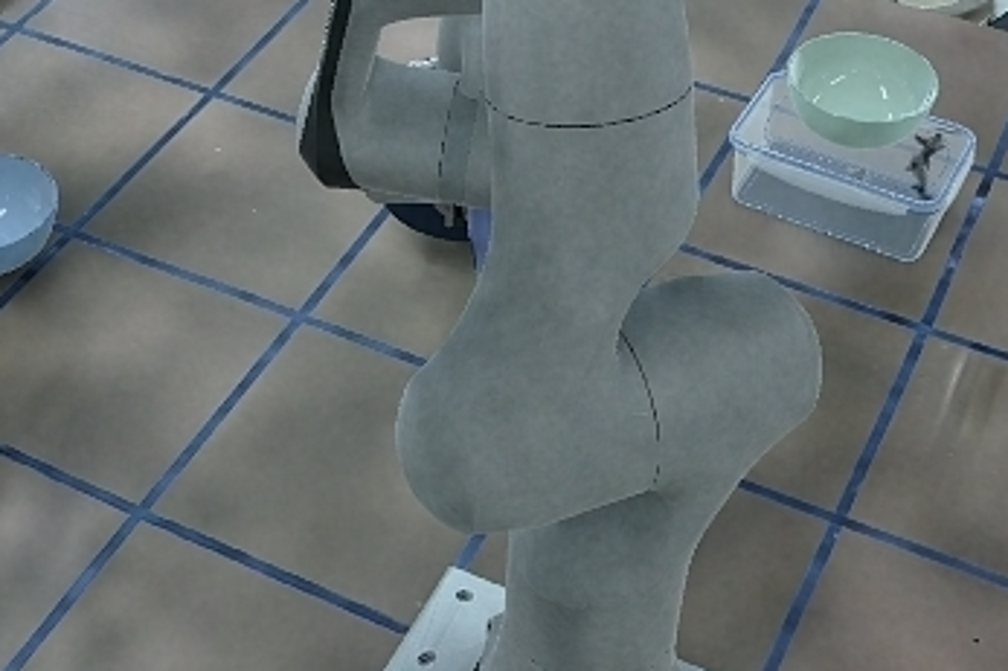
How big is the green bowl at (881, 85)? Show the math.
Physical size ≈ 13.8 cm
Edges: (790, 91), (937, 91)
Size in the image = 937 - 790 = 147 px
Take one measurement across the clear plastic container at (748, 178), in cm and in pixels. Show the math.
Physical size ≈ 18.3 cm
Edges: (735, 179), (932, 236)
Size in the image = √((932 - 735)² + (236 - 179)²) = 205 px
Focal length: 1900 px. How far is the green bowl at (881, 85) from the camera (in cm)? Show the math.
Distance from the camera = focal length × physical size / size in the image = 1900 × 13.8 / 147 = 178.4 cm
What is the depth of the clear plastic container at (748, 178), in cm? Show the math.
Distance from the camera = focal length × physical size / size in the image = 1900 × 18.3 / 205 = 169.6 cm
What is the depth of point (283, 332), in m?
1.629
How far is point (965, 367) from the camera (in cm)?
160.6
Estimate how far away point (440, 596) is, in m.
1.395
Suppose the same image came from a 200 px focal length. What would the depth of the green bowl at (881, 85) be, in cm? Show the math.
Distance from the camera = focal length × physical size / size in the image = 200 × 13.8 / 147 = 18.8 cm
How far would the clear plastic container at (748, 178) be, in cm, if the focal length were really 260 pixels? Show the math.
Distance from the camera = focal length × physical size / size in the image = 260 × 18.3 / 205 = 23.2 cm
